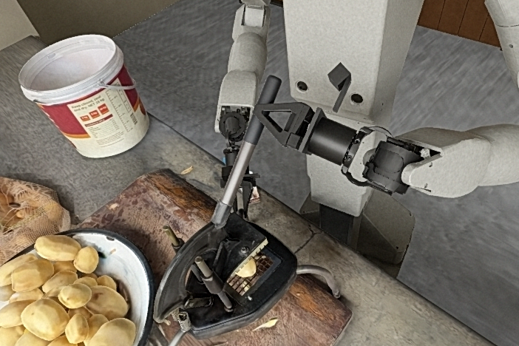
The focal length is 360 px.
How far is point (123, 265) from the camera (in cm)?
89.9
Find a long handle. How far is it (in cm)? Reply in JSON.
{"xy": [252, 138], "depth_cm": 55.5}
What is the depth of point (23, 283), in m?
0.80
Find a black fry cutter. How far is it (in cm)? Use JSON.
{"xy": [204, 302], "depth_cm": 67.0}
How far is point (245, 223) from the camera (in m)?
0.66
